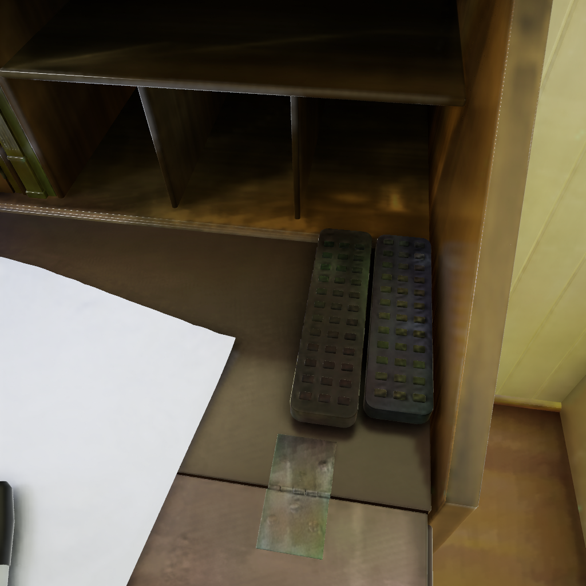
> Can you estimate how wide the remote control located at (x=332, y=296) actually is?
5 cm.
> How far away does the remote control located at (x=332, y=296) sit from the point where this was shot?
39 cm.
